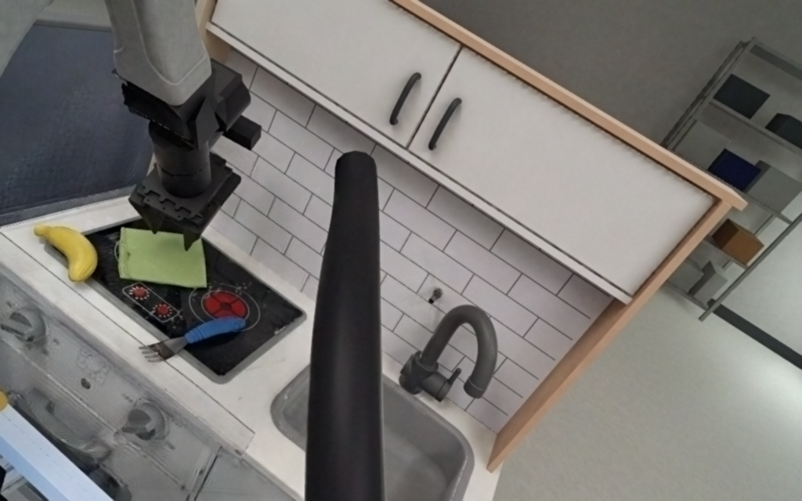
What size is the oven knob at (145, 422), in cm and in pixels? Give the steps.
Physical size ≈ 4.1 cm
Edge pixels: (127, 414), (162, 430)
Size in pixels = √((162 − 127)² + (430 − 414)²) = 38 px
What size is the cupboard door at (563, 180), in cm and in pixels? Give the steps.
Physical size ≈ 29.2 cm
Edge pixels: (434, 101), (674, 247)
Size in pixels = √((674 − 434)² + (247 − 101)²) = 281 px
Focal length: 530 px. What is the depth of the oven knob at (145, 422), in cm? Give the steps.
Depth = focal length × physical size ÷ size in pixels = 530 × 4.1 ÷ 38 = 57.2 cm
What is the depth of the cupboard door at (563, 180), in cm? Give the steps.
Depth = focal length × physical size ÷ size in pixels = 530 × 29.2 ÷ 281 = 55.1 cm
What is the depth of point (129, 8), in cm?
37.6
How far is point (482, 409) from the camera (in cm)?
74.1
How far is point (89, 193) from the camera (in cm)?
87.3
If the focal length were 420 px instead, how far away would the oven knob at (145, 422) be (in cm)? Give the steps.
Depth = focal length × physical size ÷ size in pixels = 420 × 4.1 ÷ 38 = 45.3 cm
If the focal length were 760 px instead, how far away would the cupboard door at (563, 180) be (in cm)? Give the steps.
Depth = focal length × physical size ÷ size in pixels = 760 × 29.2 ÷ 281 = 79.0 cm
